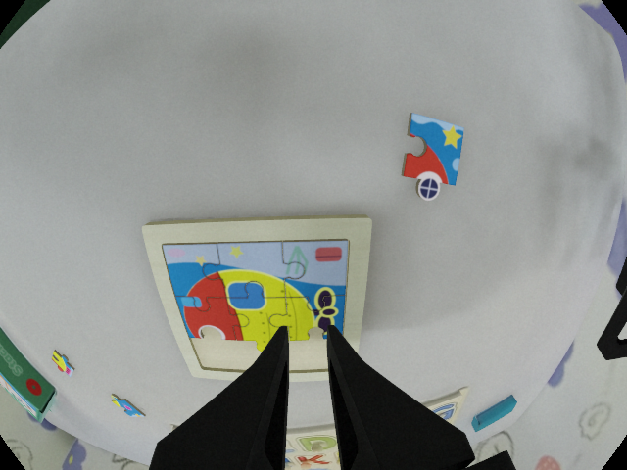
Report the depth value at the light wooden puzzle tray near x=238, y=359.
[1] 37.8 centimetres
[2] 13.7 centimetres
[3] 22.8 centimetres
2

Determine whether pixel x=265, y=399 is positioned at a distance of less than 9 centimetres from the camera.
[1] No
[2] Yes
2

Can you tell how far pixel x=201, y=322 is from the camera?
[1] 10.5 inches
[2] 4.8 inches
2

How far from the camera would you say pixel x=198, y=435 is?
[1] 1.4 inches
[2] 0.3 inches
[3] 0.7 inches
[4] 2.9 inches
1

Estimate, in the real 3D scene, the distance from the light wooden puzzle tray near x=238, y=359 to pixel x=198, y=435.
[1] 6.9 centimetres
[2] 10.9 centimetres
2

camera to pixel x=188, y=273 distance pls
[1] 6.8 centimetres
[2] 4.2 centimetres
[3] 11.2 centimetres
3

